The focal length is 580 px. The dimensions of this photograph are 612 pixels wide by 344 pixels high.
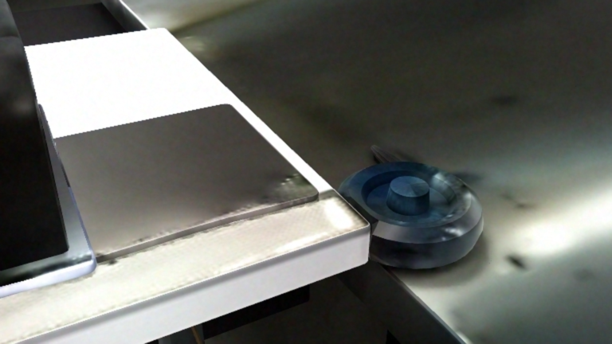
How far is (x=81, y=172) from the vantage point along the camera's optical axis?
18.64 inches

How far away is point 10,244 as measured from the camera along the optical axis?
36.1 cm

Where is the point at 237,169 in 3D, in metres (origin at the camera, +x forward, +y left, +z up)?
(0.478, 0.057, 0.002)

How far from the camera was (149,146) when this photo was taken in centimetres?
51.1

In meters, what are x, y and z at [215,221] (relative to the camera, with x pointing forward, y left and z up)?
(0.417, 0.065, -0.036)

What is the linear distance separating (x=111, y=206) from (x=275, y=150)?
14.6cm

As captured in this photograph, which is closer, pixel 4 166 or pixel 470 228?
pixel 4 166

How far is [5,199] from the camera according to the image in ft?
1.137

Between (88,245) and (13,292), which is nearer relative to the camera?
(13,292)

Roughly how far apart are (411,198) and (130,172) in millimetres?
226

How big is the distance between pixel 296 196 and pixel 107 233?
0.138 m

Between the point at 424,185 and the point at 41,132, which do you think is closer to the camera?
the point at 41,132

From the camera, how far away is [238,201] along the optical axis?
0.438m

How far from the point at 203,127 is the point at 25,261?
21.7 centimetres

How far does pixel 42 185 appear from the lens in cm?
35.4

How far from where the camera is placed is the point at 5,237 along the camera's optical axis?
0.357m

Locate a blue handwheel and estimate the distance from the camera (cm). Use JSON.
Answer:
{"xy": [394, 194], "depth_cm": 44.1}

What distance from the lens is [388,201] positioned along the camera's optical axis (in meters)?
0.451
